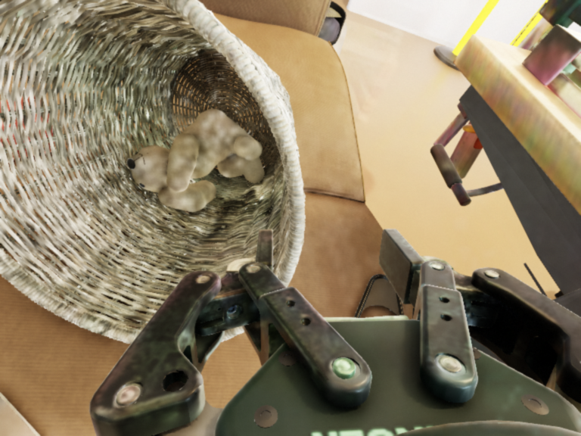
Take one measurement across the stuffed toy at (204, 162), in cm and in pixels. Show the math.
Physical size ~ 13.3 cm
Edge pixels: (156, 192), (249, 135)
Size in the image = sqrt((249 - 156)**2 + (192 - 135)**2) = 109 px
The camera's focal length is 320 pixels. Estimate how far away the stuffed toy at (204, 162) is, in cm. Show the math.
Depth = focal length * physical size / size in the image = 320 * 13.3 / 109 = 39.0 cm
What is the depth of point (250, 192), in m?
0.437
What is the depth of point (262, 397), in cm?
7.3
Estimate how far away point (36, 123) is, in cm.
28.4
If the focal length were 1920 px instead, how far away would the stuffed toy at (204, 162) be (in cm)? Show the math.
Depth = focal length * physical size / size in the image = 1920 * 13.3 / 109 = 234.3 cm
